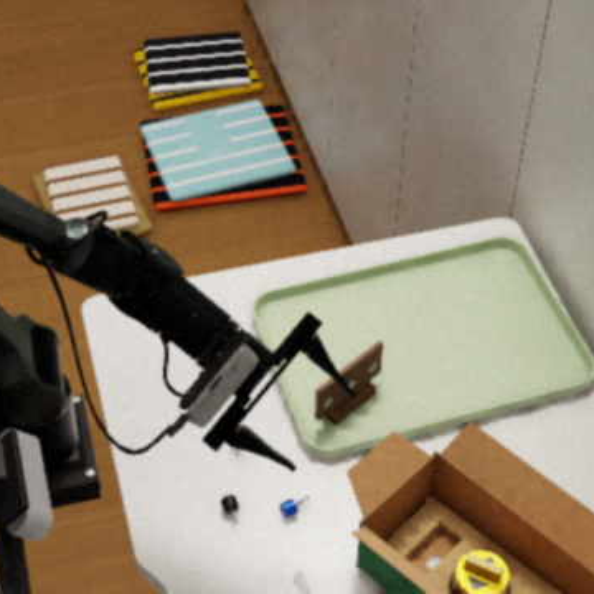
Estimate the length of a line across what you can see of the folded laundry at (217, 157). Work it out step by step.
Actual size ~ 33.8 cm
Opposite edges: (148, 169), (295, 144)
Apparent size = sqrt((295 - 148)**2 + (169 - 144)**2) = 149 px
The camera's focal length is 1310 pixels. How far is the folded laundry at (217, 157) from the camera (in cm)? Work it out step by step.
Distance from the camera = focal length * actual size / apparent size = 1310 * 33.8 / 149 = 297.2 cm
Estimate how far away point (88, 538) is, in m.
2.316
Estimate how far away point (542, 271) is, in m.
1.730
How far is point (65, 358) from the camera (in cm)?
259.1
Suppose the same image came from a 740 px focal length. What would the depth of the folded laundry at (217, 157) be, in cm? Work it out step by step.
Distance from the camera = focal length * actual size / apparent size = 740 * 33.8 / 149 = 167.9 cm
